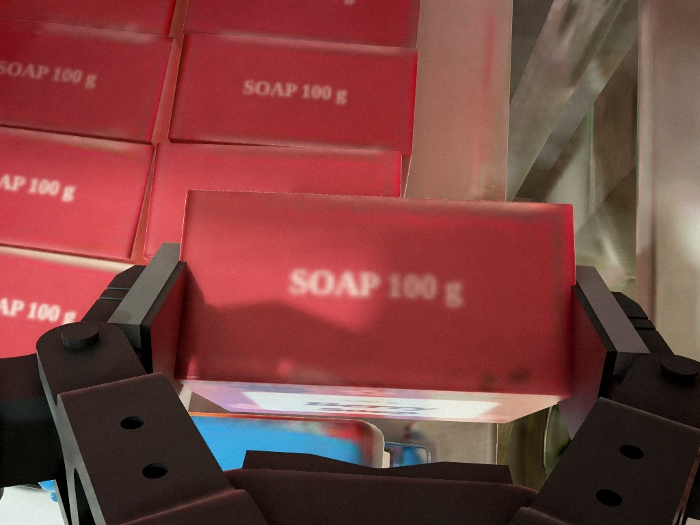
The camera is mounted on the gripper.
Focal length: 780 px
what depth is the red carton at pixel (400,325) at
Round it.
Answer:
Approx. 14 centimetres
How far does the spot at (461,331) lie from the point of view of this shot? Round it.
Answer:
Approx. 14 centimetres
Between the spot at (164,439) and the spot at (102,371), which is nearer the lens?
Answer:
The spot at (164,439)
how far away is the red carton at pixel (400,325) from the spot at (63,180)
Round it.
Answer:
Approx. 13 centimetres
